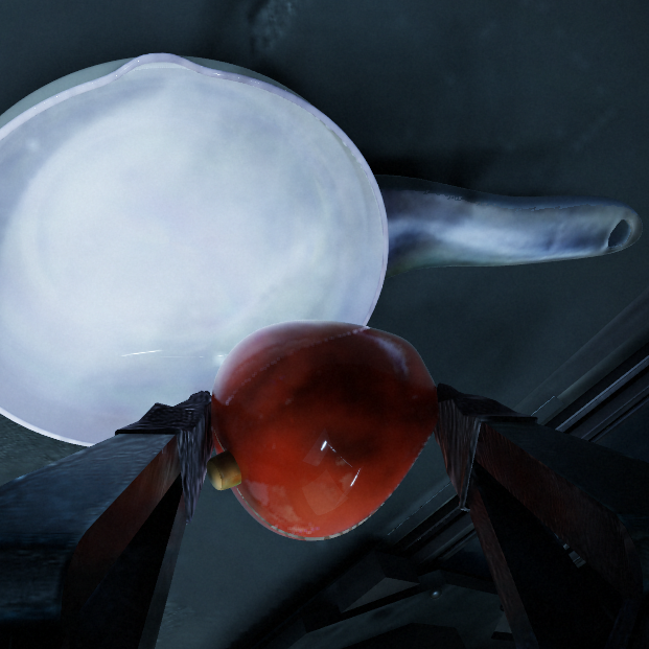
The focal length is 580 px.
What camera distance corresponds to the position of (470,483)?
129mm

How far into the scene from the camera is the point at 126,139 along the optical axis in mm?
149

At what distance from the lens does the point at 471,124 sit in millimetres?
187

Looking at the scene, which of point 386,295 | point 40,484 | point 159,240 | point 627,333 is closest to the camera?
point 40,484

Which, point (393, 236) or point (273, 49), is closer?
point (273, 49)

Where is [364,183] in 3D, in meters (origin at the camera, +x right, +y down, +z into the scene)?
(0.011, -0.038, 0.157)

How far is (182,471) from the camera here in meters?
0.12

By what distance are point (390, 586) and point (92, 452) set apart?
0.26 meters

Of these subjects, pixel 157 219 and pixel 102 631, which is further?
pixel 157 219

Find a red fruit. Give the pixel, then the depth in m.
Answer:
(325, 388), 0.119 m

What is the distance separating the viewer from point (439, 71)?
0.562 feet

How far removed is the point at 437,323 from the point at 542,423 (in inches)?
5.19

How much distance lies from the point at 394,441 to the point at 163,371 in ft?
0.33

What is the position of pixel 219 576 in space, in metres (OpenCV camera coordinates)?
(-0.056, 0.135, 0.309)

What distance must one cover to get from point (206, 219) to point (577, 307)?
0.18m

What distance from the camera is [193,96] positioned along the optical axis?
14.7 centimetres

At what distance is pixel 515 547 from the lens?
0.370 feet

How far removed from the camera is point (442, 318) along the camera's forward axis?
0.792 feet
